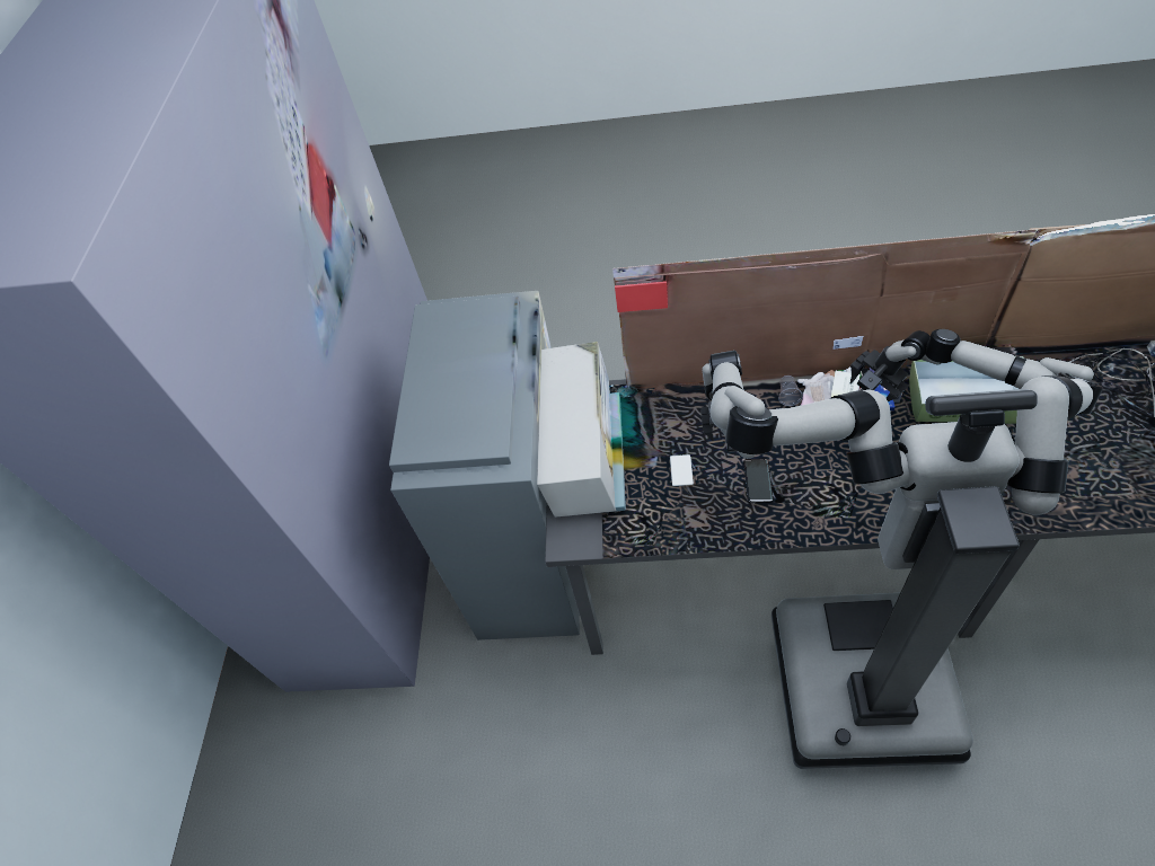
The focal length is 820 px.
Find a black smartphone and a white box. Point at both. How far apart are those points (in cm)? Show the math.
Black smartphone: pixel (763, 479), depth ≈ 214.5 cm
White box: pixel (576, 441), depth ≈ 209.1 cm
Difference across the image ≈ 49.9 cm
Depth difference = 214.5 − 209.1 = 5.4 cm
Total distance = √(difference across the image² + depth difference²) = √(49.9² + 5.4²) = 50.2 cm
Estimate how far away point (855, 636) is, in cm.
241.4
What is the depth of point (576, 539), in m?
2.124
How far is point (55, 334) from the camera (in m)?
1.330
